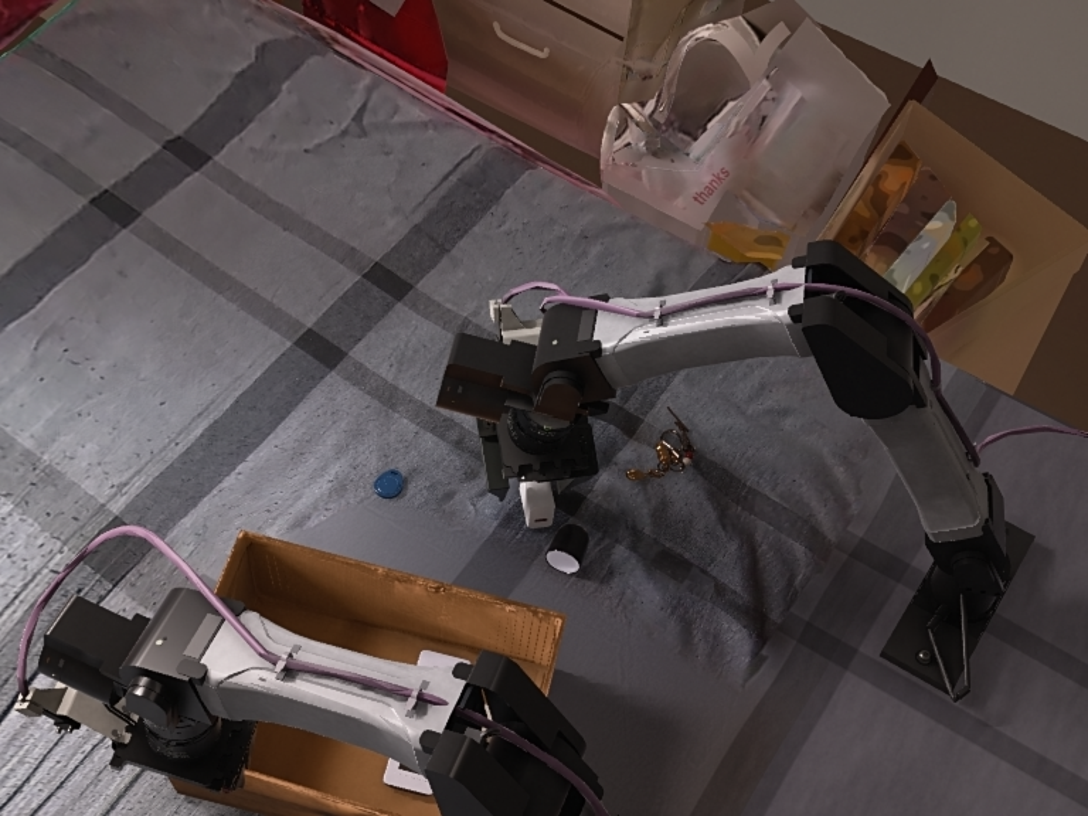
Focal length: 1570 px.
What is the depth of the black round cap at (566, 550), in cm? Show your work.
Physical span ≈ 5.0 cm
Endpoints: (557, 570), (580, 525)
Span in pixels = √((580 − 557)² + (570 − 525)²) = 51 px
Depth = focal length × physical span / span in pixels = 1570 × 5.0 / 51 = 153.9 cm
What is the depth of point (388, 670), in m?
1.018
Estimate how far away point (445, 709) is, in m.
0.991
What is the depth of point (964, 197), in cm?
222.1
